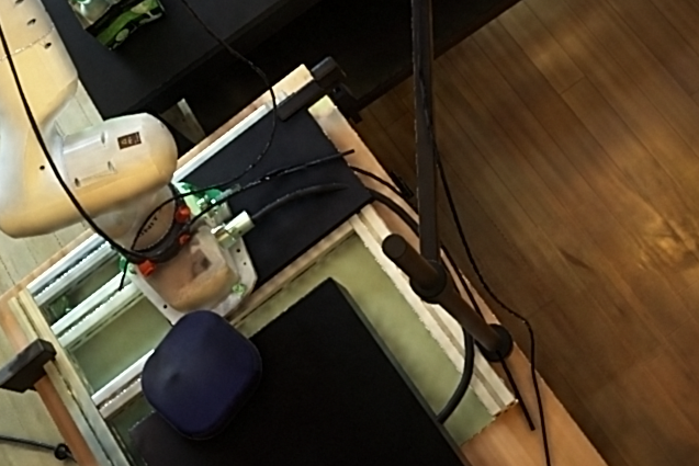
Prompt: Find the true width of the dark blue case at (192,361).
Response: Around 15 cm

